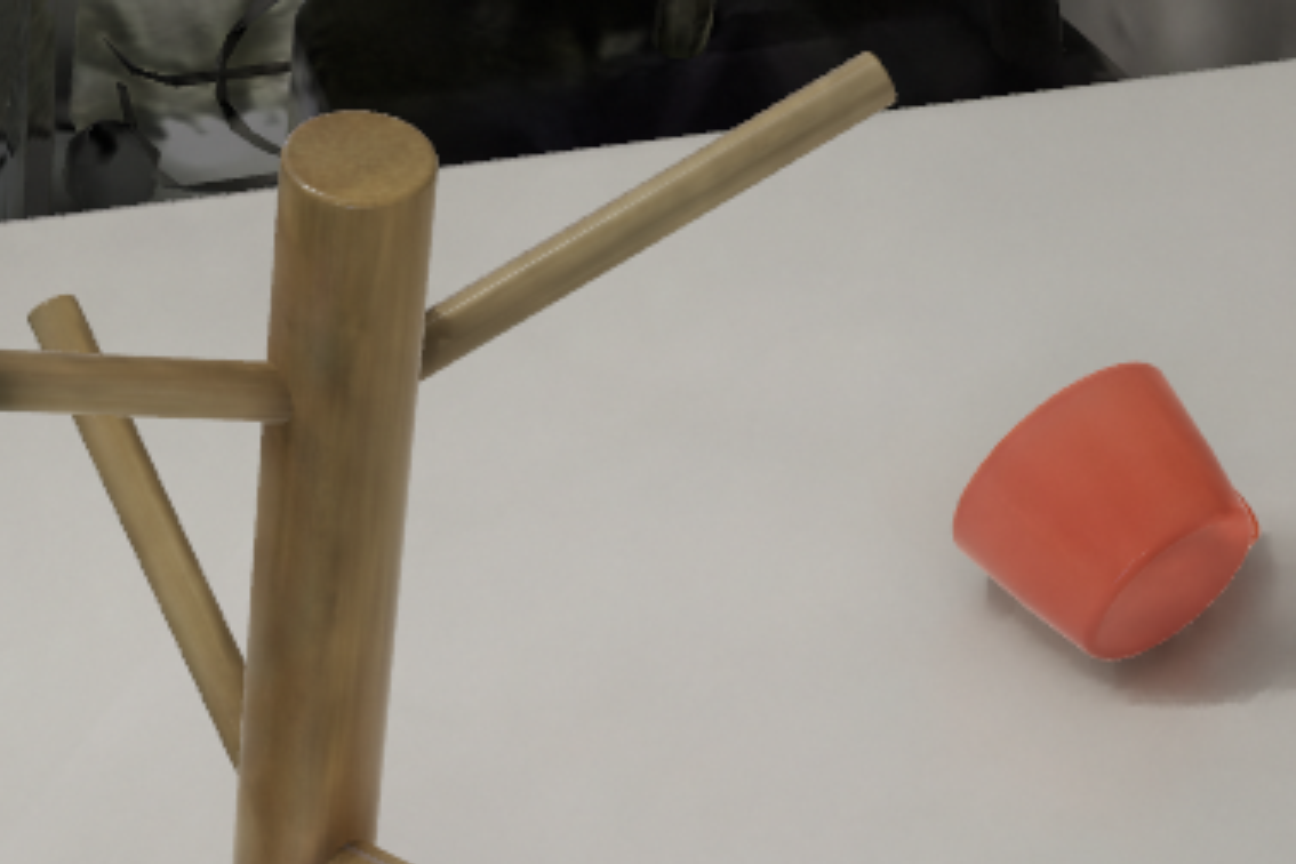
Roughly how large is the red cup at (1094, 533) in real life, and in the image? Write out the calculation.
Actual span ≈ 5.4 cm
Edges: (1021, 606), (1199, 429)
Apparent span = √((1199 − 1021)² + (606 − 429)²) = 251 px
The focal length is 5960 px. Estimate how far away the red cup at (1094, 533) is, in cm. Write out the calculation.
Depth = focal length × actual span ÷ apparent span = 5960 × 5.4 ÷ 251 = 128.2 cm
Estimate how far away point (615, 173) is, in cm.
142.2
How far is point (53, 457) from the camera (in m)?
1.34
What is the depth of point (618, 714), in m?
1.29
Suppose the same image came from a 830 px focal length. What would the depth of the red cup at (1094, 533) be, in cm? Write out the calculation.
Depth = focal length × actual span ÷ apparent span = 830 × 5.4 ÷ 251 = 17.9 cm
